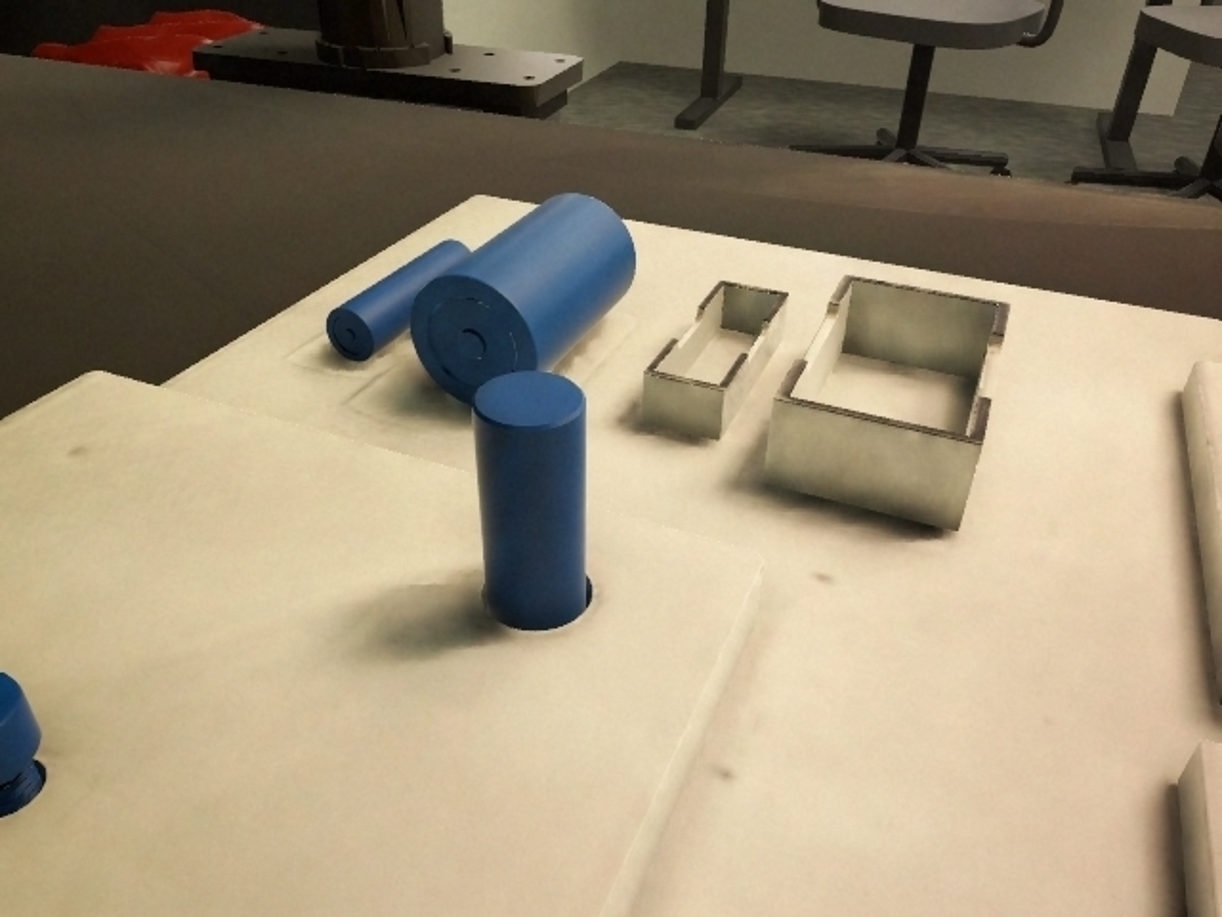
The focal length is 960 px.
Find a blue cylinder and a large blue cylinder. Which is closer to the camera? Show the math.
Blue cylinder: pixel (547, 419), depth ≈ 12.6 cm
Large blue cylinder: pixel (470, 312), depth ≈ 20.8 cm
Depths: 12.6 < 20.8
Closer: blue cylinder
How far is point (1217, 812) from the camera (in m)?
0.125
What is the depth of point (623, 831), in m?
0.115
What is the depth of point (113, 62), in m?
1.000
